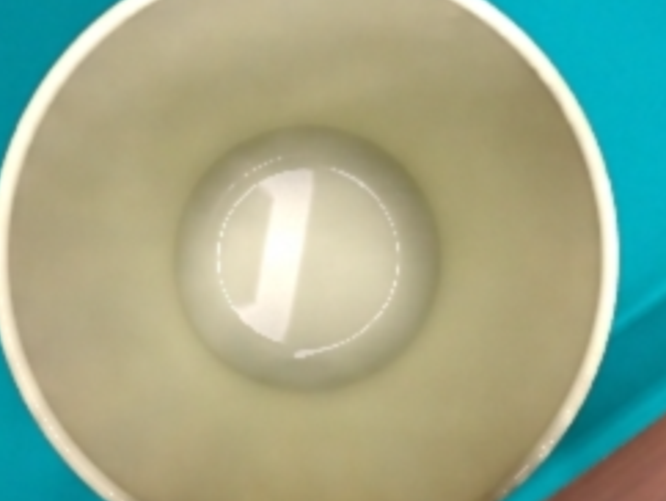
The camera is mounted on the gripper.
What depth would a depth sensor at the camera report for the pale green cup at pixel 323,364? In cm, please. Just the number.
19.7
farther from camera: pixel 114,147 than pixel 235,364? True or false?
False
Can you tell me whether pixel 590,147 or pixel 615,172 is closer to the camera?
pixel 590,147
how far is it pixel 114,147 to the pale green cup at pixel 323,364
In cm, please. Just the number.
7.4
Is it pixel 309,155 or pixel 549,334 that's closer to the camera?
pixel 549,334
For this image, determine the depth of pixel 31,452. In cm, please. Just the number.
19.9
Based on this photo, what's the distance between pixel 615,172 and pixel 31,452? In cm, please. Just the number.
13.6
